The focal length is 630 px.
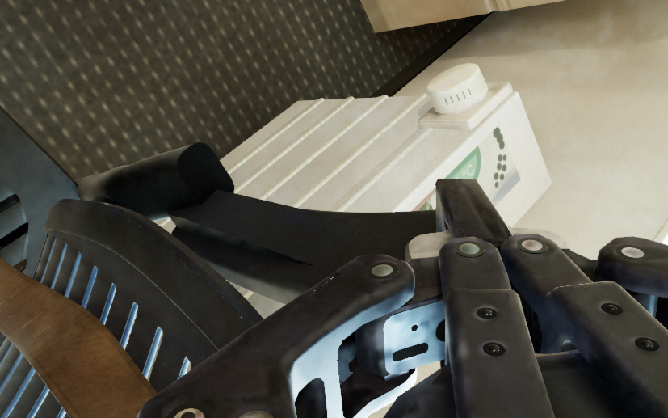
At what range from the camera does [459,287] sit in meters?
0.113

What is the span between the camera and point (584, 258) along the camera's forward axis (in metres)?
0.131

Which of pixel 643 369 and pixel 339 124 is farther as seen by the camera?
pixel 339 124

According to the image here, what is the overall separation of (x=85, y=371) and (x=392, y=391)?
0.192 m

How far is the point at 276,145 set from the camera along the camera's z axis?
0.884m

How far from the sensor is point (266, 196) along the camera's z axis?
29.30 inches

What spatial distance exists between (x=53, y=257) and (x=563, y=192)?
20.67 inches

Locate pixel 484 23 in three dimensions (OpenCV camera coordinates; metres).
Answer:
(0.313, -0.385, 1.291)

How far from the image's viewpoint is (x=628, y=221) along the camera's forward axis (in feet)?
1.981

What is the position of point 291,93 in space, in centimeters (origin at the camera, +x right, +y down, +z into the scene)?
(-7.6, -21.0, 113.7)

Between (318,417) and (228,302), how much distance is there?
168 millimetres

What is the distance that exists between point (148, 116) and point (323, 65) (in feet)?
1.141

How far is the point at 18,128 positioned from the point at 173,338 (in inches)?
12.03

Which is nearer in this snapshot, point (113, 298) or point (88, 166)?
point (113, 298)

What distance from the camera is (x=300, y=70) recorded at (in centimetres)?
114.2

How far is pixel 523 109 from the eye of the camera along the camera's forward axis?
669 millimetres

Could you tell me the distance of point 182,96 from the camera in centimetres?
102.0

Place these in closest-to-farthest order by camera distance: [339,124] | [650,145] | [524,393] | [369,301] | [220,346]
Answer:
[524,393]
[369,301]
[220,346]
[650,145]
[339,124]

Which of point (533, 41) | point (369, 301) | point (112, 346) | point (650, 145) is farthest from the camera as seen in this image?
point (533, 41)

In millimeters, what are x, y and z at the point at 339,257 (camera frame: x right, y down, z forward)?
(2, 19, 248)

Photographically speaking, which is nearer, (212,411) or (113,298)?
(212,411)

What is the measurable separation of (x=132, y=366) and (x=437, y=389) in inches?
8.50

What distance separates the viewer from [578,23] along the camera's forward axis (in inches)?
41.66
